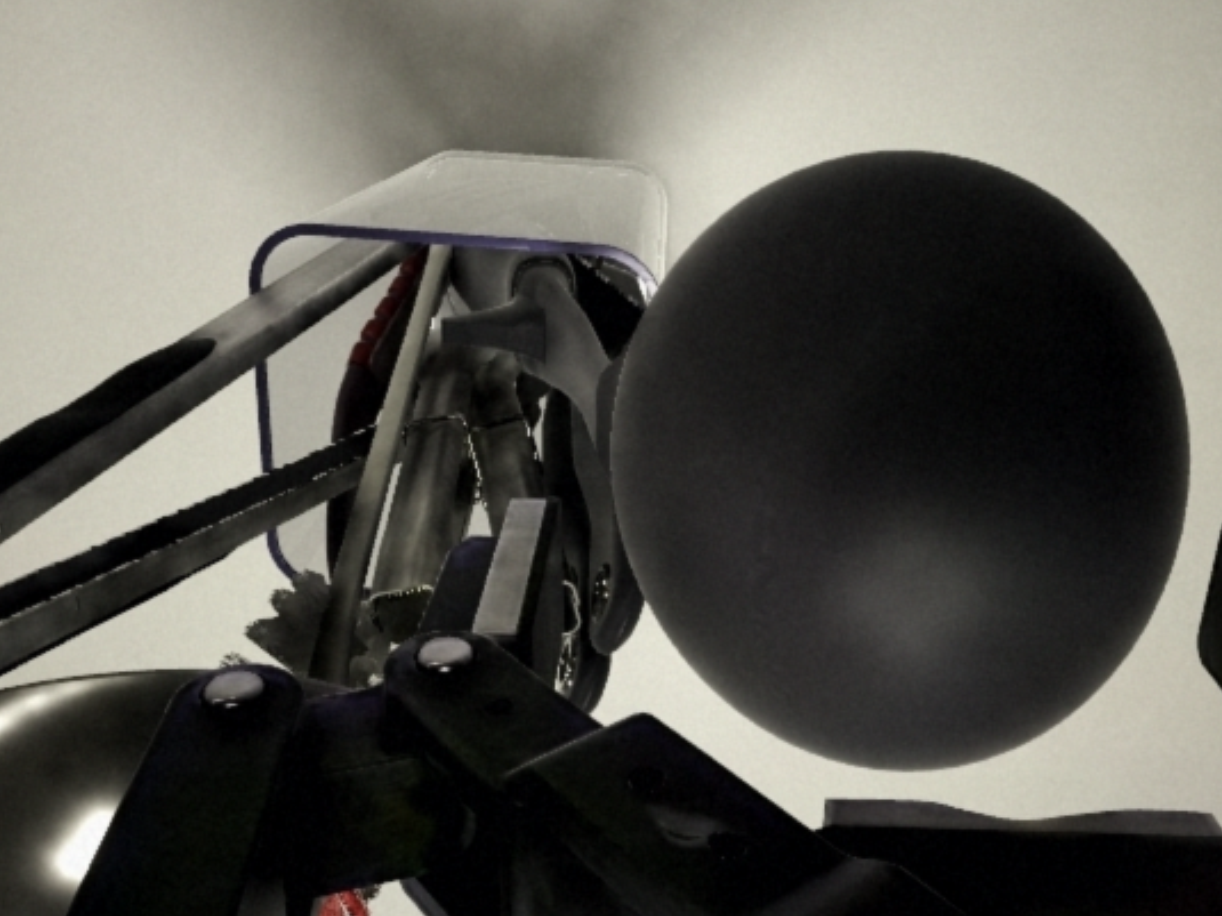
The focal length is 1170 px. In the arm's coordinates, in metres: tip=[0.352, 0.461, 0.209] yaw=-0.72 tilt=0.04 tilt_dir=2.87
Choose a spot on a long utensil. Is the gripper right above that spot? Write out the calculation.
Long utensil: at (110, 581)
Spot straight below the gripper: (774, 178)
Offset right in the image ≈ -0.143 m
Offset up in the image ≈ -0.043 m
Image right, in the arm's axes = (cos(yaw), sin(yaw)) = (cos(-0.72), sin(-0.72)) = (0.752, -0.659)
Image up, in the arm's axes = (-sin(yaw), cos(yaw)) = (0.659, 0.752)
Move = offset right × image right + offset up × image up = -0.143 × (0.752, -0.659) + (-0.043) × (0.659, 0.752) = (-0.136, 0.062) m
Goal = tip + move = (0.352, 0.461) + (-0.136, 0.062) = (0.216, 0.523) m
Distance to move = √((-0.136)² + 0.062²) = 0.149 m
Lined up (within 0.02 m)? 0.149 ≥ 0.02, so no
